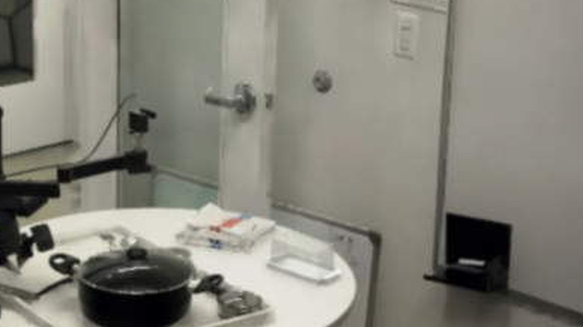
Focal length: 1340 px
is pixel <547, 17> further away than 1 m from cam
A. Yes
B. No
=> A
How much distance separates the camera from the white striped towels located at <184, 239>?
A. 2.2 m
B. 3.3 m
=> B
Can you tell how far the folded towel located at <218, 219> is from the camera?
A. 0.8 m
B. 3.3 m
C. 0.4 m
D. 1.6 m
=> B
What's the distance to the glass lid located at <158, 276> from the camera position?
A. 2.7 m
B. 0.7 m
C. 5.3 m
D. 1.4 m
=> A
